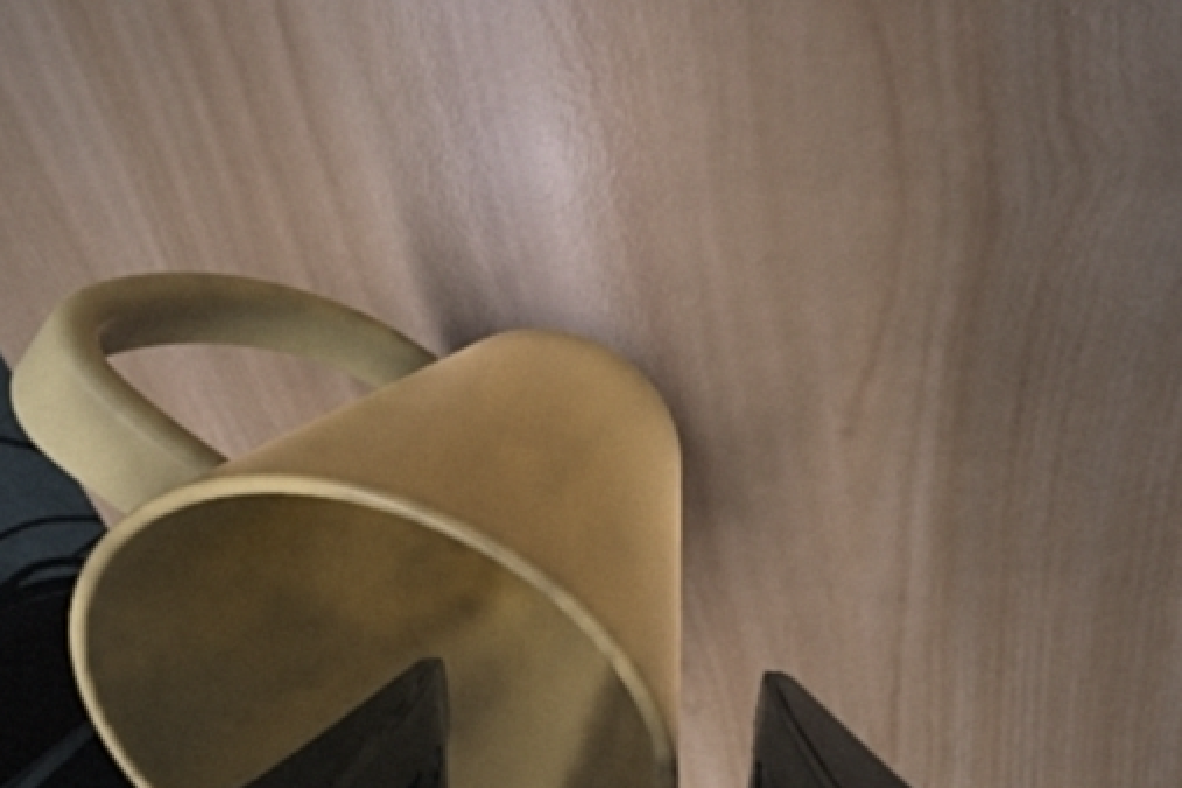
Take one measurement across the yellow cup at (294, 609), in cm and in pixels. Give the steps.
True size ≈ 8.2 cm
Edges: (72, 609), (680, 609)
Apparent size = 680 - 72 = 608 px
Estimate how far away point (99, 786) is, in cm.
102.6
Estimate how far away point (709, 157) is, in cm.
14.2
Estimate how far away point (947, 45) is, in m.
0.13
